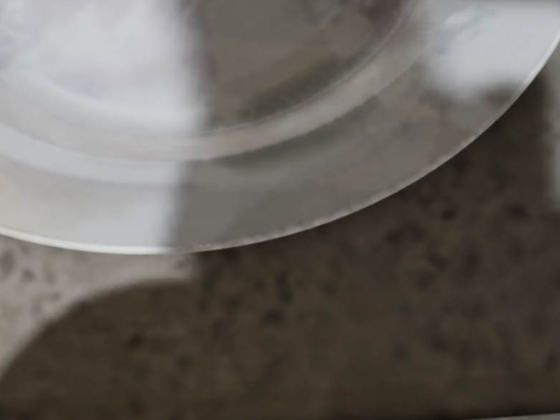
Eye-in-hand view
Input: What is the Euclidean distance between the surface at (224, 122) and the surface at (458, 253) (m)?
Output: 0.073 m.
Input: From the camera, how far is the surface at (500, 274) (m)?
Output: 0.271 m.
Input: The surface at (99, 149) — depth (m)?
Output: 0.271 m.
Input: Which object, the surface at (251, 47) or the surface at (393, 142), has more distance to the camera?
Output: The surface at (251, 47).
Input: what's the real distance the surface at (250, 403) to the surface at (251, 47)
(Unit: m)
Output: 0.102 m.
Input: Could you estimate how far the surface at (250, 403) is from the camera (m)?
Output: 0.260 m.
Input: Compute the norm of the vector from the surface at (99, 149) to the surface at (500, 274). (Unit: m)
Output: 0.109 m.
